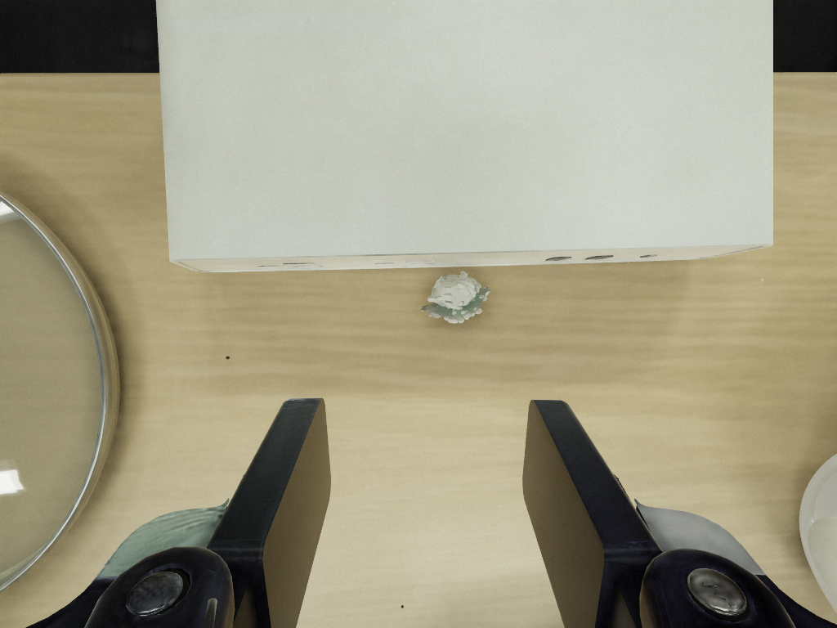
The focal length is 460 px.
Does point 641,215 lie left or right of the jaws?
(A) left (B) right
B
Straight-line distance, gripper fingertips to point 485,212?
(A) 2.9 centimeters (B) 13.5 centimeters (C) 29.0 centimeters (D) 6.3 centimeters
D
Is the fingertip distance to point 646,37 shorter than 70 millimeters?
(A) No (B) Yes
A
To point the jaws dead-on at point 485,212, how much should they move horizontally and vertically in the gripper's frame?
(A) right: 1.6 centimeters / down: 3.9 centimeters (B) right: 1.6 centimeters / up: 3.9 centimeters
B
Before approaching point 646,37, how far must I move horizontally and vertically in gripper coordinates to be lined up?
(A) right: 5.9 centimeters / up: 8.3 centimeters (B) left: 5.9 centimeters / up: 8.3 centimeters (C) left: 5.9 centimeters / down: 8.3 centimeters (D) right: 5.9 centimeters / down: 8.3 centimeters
A
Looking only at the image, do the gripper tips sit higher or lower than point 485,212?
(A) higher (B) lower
B
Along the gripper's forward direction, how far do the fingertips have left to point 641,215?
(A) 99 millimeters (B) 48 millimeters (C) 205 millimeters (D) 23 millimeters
B
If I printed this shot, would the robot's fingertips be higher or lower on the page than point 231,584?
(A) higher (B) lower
A
